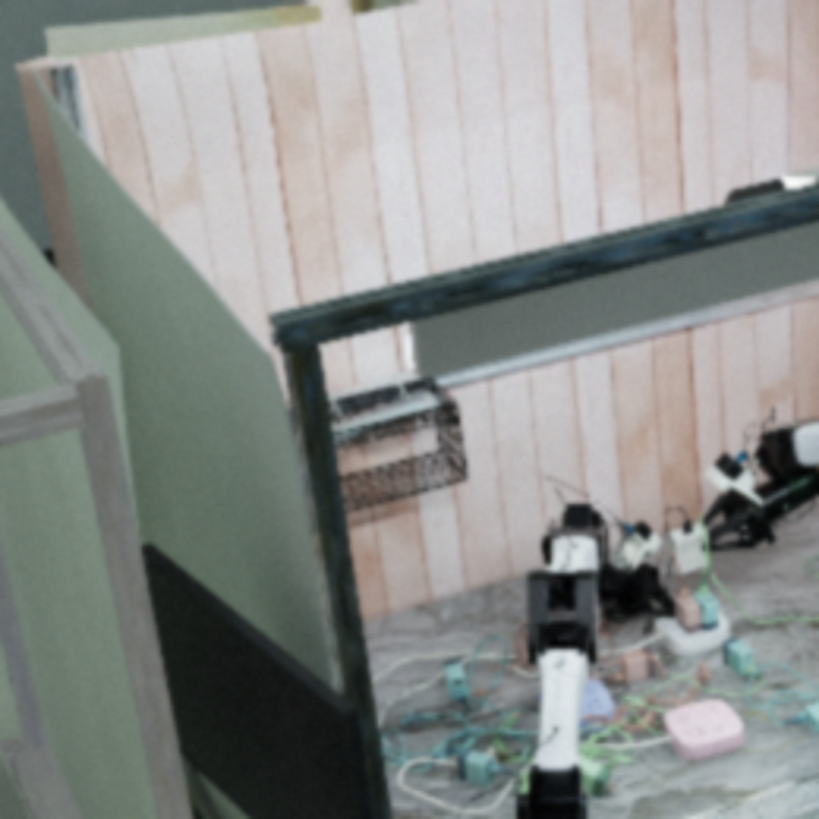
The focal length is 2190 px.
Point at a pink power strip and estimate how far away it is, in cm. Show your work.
Pixel: (691, 732)
Endpoints: (664, 740), (739, 721)
Span in pixels = √((739 − 664)² + (740 − 721)²) = 77 px
Physical span ≈ 10.8 cm
Depth = focal length × physical span ÷ span in pixels = 2190 × 10.8 ÷ 77 = 307.2 cm
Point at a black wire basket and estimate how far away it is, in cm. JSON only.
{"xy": [407, 426], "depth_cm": 316.2}
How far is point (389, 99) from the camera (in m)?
3.118
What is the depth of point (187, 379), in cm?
241.4
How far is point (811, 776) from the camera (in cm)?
297.6
